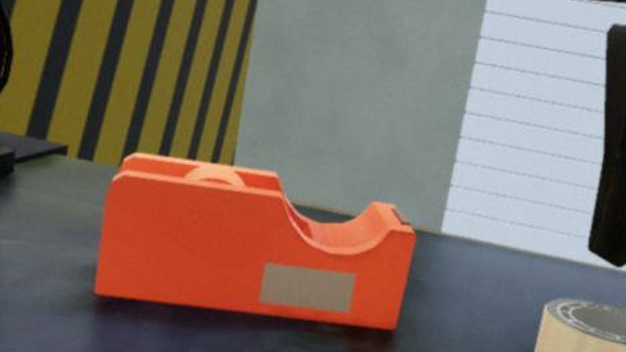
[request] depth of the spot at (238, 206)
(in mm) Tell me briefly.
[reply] About 281 mm.
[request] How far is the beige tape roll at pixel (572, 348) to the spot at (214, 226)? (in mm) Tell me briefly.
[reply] Around 114 mm, point to point.
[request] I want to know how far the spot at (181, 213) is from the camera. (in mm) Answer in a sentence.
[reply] It's roughly 280 mm from the lens.
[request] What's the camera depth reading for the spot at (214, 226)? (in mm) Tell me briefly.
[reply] 282 mm from the camera.
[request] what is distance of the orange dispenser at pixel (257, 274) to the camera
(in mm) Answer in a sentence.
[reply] It's roughly 286 mm from the lens.
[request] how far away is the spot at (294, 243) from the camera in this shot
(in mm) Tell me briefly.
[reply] Around 285 mm.
